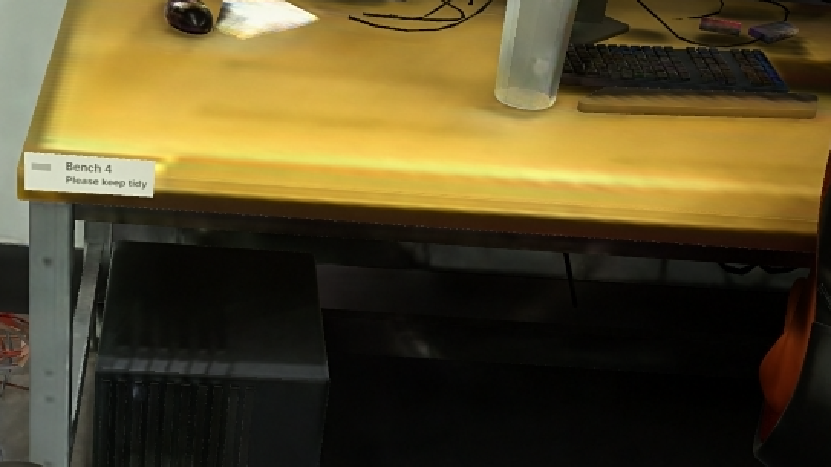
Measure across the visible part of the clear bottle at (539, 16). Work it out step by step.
Real size ~ 9.0 cm
Edges: (506, 9), (573, 24)
Apparent size = sqrt((573 - 506)**2 + (24 - 9)**2) = 69 px
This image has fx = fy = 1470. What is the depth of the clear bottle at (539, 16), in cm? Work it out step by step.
Depth = focal length * real size / apparent size = 1470 * 9.0 / 69 = 191.7 cm
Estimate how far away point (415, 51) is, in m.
2.145
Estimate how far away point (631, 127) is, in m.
1.949
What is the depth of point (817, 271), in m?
1.660
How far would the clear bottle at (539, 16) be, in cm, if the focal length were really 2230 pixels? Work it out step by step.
Depth = focal length * real size / apparent size = 2230 * 9.0 / 69 = 290.9 cm
